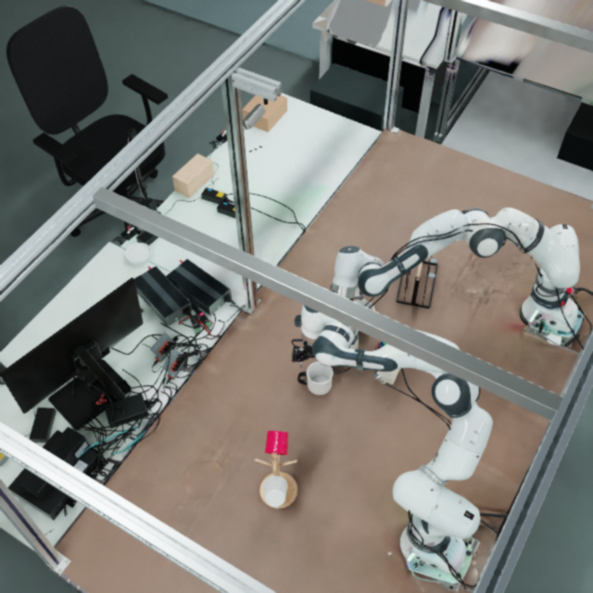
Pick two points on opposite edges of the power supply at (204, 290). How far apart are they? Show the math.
Physical size ~ 24.8 cm
Endpoints: (175, 269), (223, 304)
Apparent size = sqrt((223 - 175)**2 + (304 - 269)**2) = 59 px
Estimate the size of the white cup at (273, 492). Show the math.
Physical size ~ 9.5 cm
Endpoints: (271, 505), (277, 475)
Apparent size = sqrt((277 - 271)**2 + (505 - 475)**2) = 31 px
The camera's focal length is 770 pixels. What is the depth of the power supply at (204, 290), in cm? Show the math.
Depth = focal length * physical size / apparent size = 770 * 24.8 / 59 = 323.7 cm
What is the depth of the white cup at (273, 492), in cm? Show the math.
Depth = focal length * physical size / apparent size = 770 * 9.5 / 31 = 236.0 cm
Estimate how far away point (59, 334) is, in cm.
248.7
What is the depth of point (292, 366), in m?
2.872
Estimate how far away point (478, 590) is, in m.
1.248
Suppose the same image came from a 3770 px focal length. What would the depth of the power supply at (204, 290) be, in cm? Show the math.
Depth = focal length * physical size / apparent size = 3770 * 24.8 / 59 = 1584.7 cm
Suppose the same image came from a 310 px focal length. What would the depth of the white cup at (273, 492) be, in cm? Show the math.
Depth = focal length * physical size / apparent size = 310 * 9.5 / 31 = 95.0 cm
